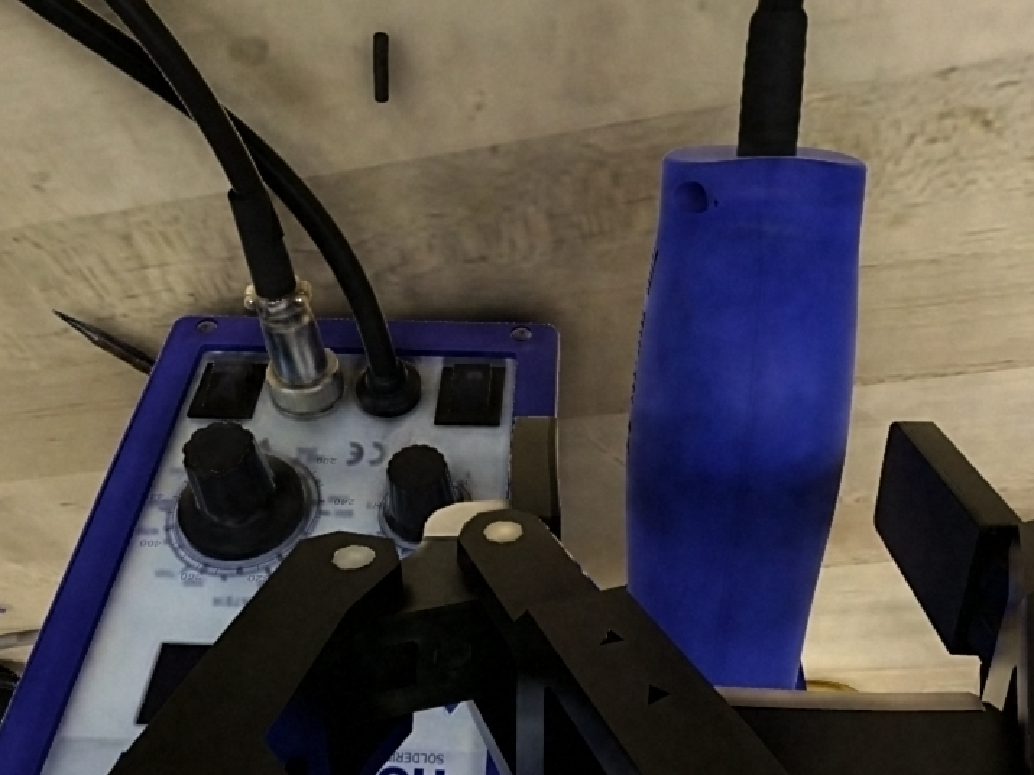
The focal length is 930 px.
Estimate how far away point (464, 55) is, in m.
0.190
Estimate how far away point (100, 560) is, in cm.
19.4
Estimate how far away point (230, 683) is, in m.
0.092
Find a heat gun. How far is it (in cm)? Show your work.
Position in the image: (733, 372)
Edges: (639, 333), (854, 357)
Size in the image = √((854 - 639)² + (357 - 333)²) = 216 px
Real size ≈ 3.4 cm
Distance from the camera = focal length · real size / size in the image = 930 · 3.4 / 216 = 14.6 cm
